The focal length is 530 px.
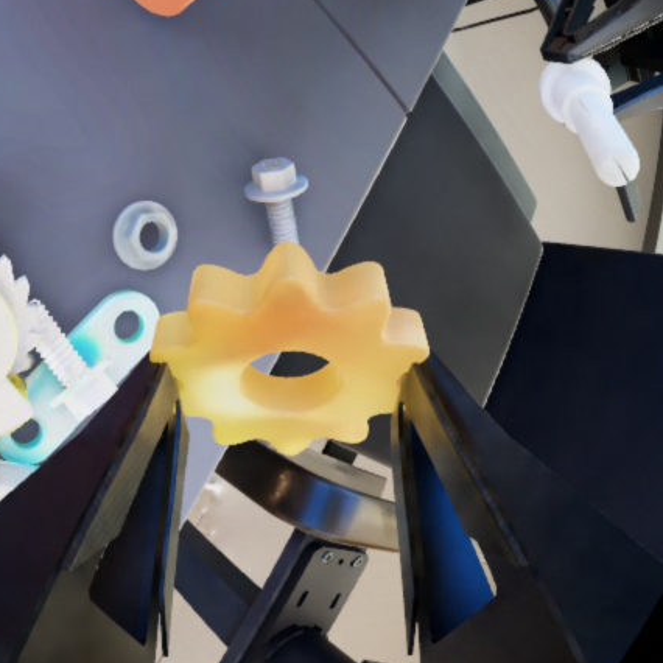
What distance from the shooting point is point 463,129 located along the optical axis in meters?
0.624

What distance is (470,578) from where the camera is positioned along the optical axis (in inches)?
3.68

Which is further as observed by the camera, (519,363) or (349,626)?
(349,626)

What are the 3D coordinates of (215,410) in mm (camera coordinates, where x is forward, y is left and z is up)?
(107, 24, -16)

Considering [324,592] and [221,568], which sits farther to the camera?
[221,568]

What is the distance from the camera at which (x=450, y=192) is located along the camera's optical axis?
626 mm

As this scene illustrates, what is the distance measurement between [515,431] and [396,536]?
1.379ft

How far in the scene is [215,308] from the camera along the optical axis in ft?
0.284

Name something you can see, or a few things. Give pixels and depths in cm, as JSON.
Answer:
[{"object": "white plastic bolt", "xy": [83, 383], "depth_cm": 19.6}, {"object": "grey plastic bolt", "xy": [276, 196], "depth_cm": 25.2}, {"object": "grey plastic nut", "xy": [143, 260], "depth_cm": 23.9}, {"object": "orange gear", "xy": [298, 307], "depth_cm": 8.8}]

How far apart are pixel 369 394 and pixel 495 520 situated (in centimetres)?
4.8

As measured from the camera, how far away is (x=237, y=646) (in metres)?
0.342

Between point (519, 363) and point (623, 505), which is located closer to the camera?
point (623, 505)

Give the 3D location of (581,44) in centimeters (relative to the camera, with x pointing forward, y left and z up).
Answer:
(14.5, -8.6, 9.2)

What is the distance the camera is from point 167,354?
0.094 m

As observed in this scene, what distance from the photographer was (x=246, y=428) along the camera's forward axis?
4.45 inches

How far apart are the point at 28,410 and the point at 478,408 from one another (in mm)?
170

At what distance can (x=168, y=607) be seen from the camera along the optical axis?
0.091 meters
